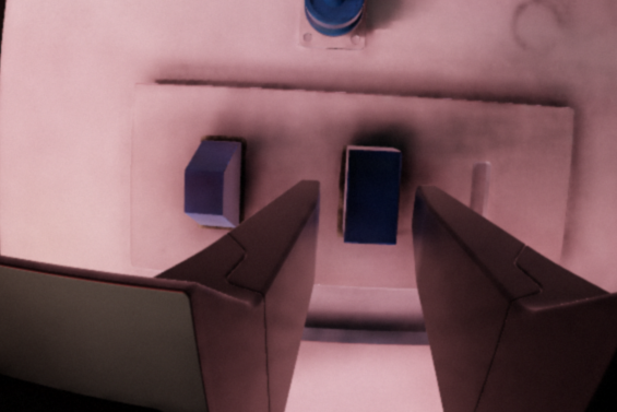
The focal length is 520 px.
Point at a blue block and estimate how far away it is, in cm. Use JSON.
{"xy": [223, 187], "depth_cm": 11.1}
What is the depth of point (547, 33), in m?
0.135
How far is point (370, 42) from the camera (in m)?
0.136
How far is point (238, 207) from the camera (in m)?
0.128
